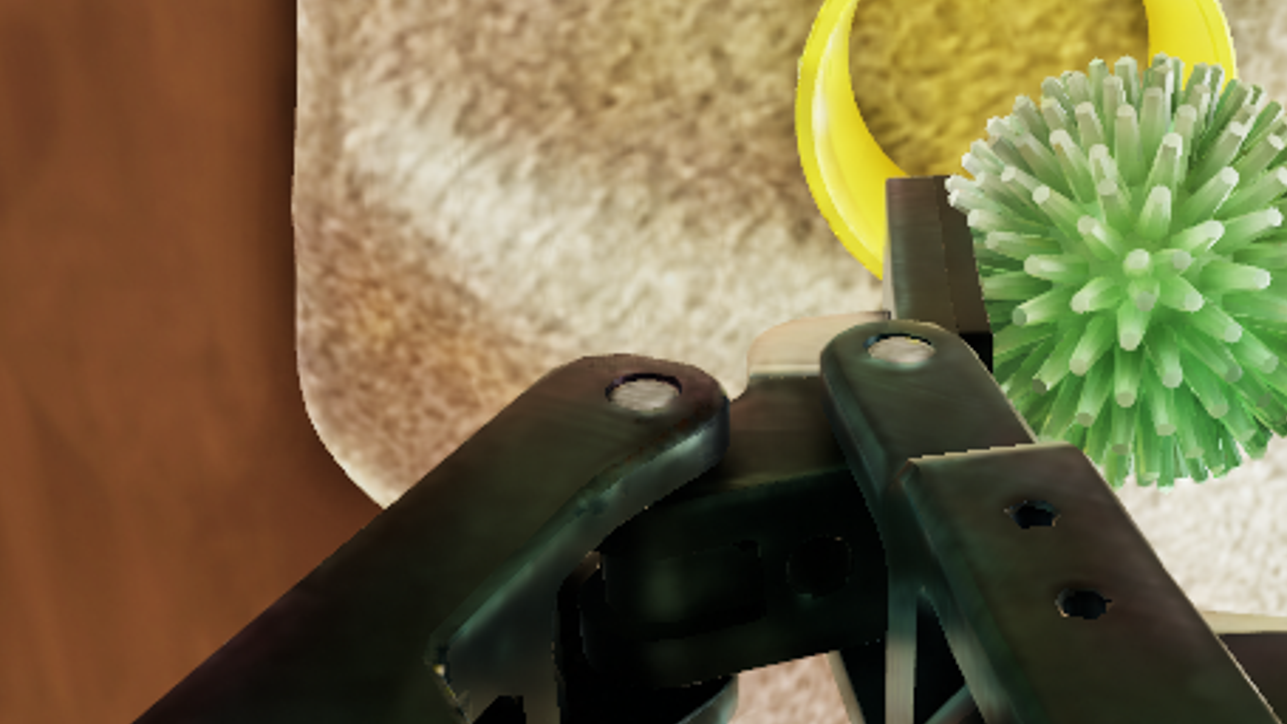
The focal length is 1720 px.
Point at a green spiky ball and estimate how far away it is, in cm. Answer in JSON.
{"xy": [1087, 205], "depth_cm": 14.9}
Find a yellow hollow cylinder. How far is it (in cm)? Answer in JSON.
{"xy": [838, 162], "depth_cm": 24.4}
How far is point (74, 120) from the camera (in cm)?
26.3
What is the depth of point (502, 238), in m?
0.260
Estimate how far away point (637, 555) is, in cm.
11.7
